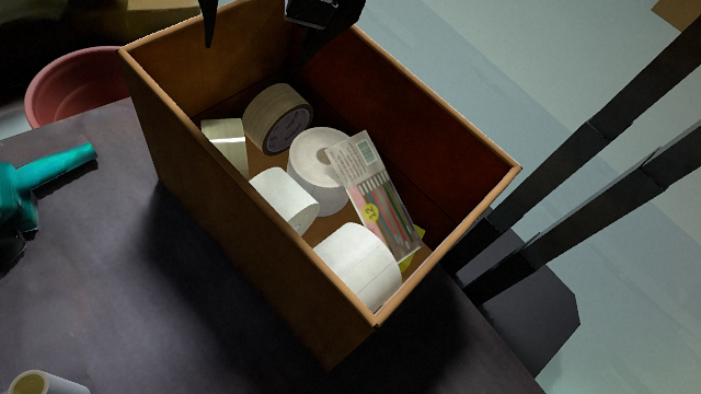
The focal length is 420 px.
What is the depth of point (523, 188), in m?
0.761
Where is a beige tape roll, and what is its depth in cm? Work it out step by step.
Location: (273, 124)
Edges: (253, 142), (300, 95)
Size in pixels = √((300 − 253)² + (142 − 95)²) = 66 px
Real size ≈ 9.3 cm
Distance from the camera = focal length × real size ÷ size in pixels = 420 × 9.3 ÷ 66 = 59.2 cm
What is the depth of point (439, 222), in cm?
56.1
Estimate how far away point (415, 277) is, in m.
0.338
